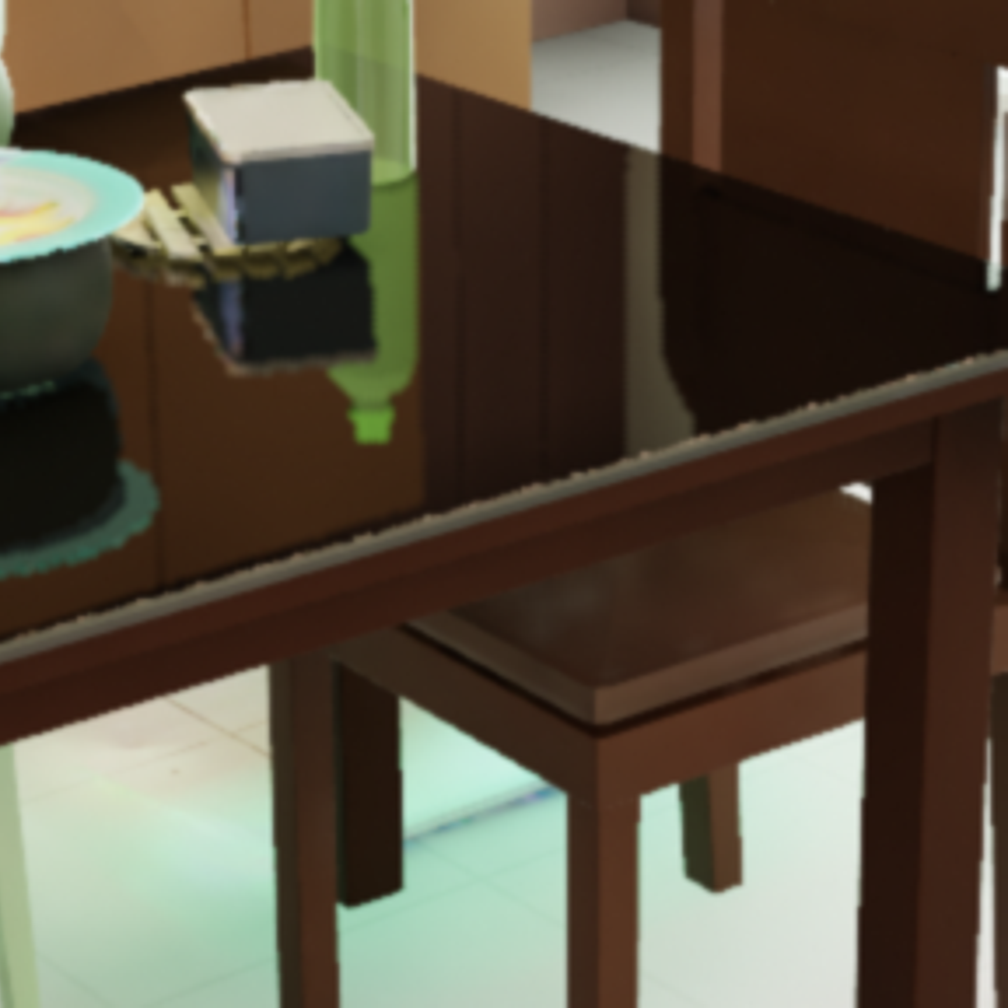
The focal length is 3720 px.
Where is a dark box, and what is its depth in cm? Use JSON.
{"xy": [253, 194], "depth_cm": 268.3}
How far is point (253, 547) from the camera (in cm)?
221.2
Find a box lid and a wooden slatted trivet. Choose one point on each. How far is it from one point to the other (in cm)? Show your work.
Box lid: at (264, 110), depth ~ 276.9 cm
Wooden slatted trivet: at (194, 204), depth ~ 279.7 cm
Difference across the image ~ 8.5 cm
Depth difference = 279.7 - 276.9 = 2.8 cm
Total distance = sqrt(difference across the image**2 + depth difference**2) = sqrt(8.5**2 + 2.8**2) = 8.9 cm
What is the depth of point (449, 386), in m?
2.448
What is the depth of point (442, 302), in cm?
260.3
